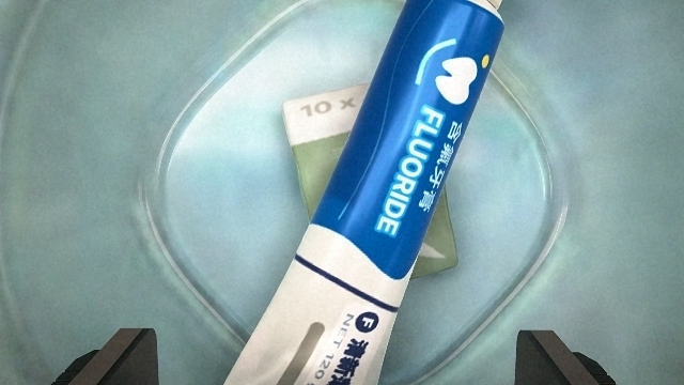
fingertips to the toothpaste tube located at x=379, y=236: 2.5 in.
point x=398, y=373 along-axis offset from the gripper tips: 4.3 in.
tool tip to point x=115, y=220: 5.1 in.
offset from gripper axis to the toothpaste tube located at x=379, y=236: 0.5 in right, 0.6 in up.
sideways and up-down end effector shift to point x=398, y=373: 0.9 in right, 2.1 in down.
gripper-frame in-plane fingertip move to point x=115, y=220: 3.3 in left, 0.5 in up.
